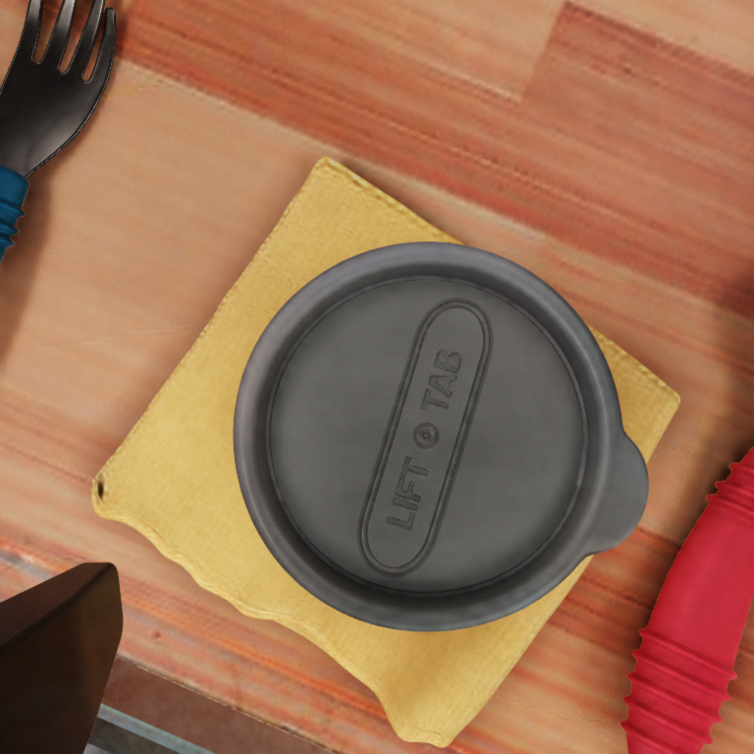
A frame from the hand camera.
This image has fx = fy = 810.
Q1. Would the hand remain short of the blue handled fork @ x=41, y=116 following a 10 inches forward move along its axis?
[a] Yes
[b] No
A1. [b]

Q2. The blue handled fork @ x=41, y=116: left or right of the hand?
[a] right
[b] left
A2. [b]

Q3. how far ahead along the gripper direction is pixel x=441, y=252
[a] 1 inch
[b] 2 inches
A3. [b]

